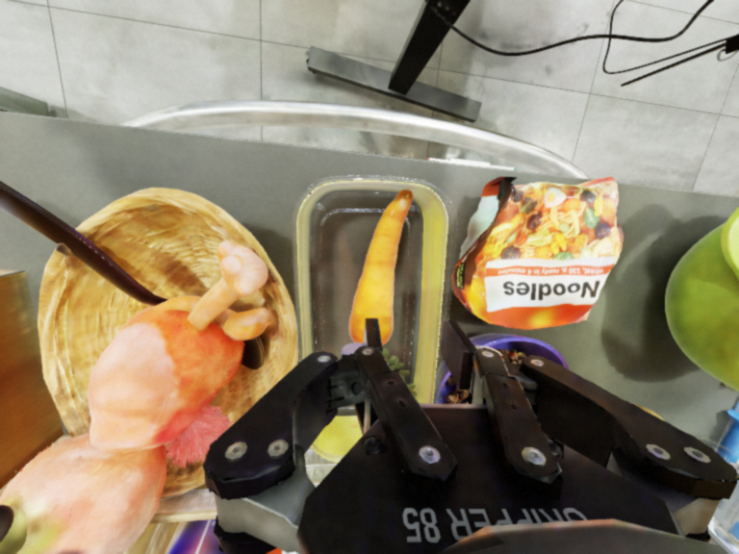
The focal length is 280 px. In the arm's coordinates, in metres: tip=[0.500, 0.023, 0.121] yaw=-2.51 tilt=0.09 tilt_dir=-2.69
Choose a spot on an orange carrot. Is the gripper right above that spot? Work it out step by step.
Orange carrot: pixel (370, 298)
Going straight down, the gripper lands at: (388, 294)
Error right in the image ≈ -0.015 m
Error up in the image ≈ -0.002 m
Image right, in the arm's axes = (cos(yaw), sin(yaw)) = (cos(-2.51), sin(-2.51)) = (-0.807, -0.590)
Image up, in the arm's axes = (-sin(yaw), cos(yaw)) = (0.590, -0.807)
Move = error right × image right + error up × image up = -0.015 × (-0.807, -0.590) + (-0.002) × (0.590, -0.807) = (0.011, 0.010) m
New position = tip + move = (0.500, 0.023) + (0.011, 0.010) = (0.511, 0.033) m
Distance to move = √(0.011² + 0.010²) = 0.015 m
Lined up (within 0.02 m)? 0.015 < 0.02, so yes
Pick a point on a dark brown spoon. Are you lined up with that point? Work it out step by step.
Dark brown spoon: pixel (23, 211)
Going straight down, the gripper lands at: (388, 294)
Error right in the image ≈ -0.216 m
Error up in the image ≈ 0.064 m
Image right, in the arm's axes = (cos(yaw), sin(yaw)) = (cos(-2.51), sin(-2.51)) = (-0.807, -0.590)
Image up, in the arm's axes = (-sin(yaw), cos(yaw)) = (0.590, -0.807)
Move = error right × image right + error up × image up = -0.216 × (-0.807, -0.590) + 0.064 × (0.590, -0.807) = (0.212, 0.076) m
New position = tip + move = (0.500, 0.023) + (0.212, 0.076) = (0.712, 0.099) m
Distance to move = √(0.212² + 0.076²) = 0.225 m
Lined up (within 0.02 m)? 0.225 ≥ 0.02, so no
